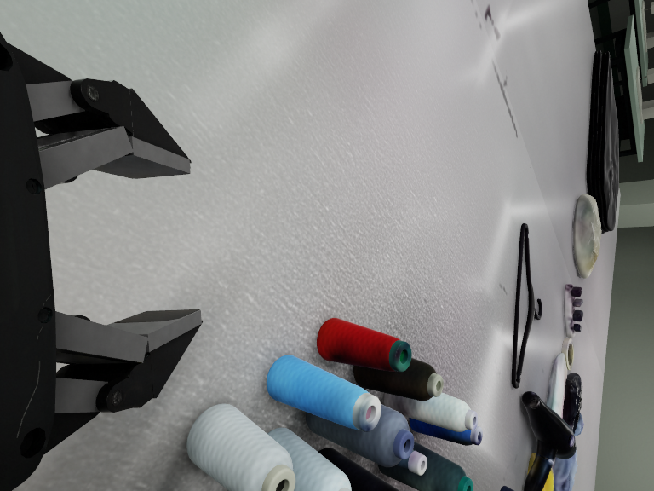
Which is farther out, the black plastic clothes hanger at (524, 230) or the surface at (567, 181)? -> the surface at (567, 181)
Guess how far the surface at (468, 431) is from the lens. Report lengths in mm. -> 462 mm
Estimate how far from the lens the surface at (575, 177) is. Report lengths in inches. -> 51.9 in
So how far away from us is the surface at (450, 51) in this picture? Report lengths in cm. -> 62.9 cm
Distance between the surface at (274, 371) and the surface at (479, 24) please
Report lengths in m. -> 0.793 m
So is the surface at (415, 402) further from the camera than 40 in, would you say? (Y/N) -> N
